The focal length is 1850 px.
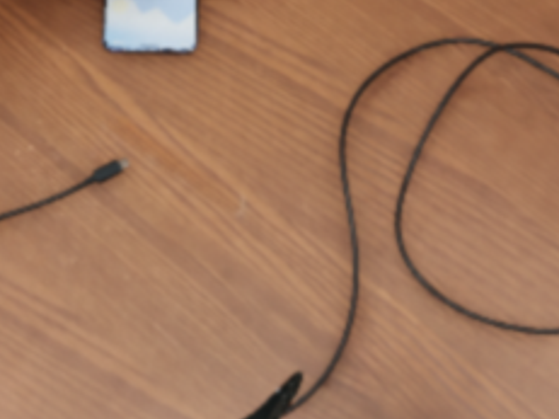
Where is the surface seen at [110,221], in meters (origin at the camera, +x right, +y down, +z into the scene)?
(-0.130, 0.009, 1.417)

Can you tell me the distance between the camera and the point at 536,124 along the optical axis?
147.0cm

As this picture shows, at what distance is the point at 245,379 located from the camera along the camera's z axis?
138.3cm

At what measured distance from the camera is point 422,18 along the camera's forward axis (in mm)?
1494

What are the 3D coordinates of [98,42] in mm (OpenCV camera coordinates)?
(-144, -133, 1467)

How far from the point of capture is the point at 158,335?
4.559 ft

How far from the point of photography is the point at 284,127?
1.45 meters

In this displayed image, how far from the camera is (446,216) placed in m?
1.44

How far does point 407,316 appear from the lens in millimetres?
1409

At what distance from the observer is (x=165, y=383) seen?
137.8 centimetres

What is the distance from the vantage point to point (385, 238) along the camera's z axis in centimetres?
142.9

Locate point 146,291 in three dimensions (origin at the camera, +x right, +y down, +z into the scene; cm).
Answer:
(-10.1, 6.2, 140.0)
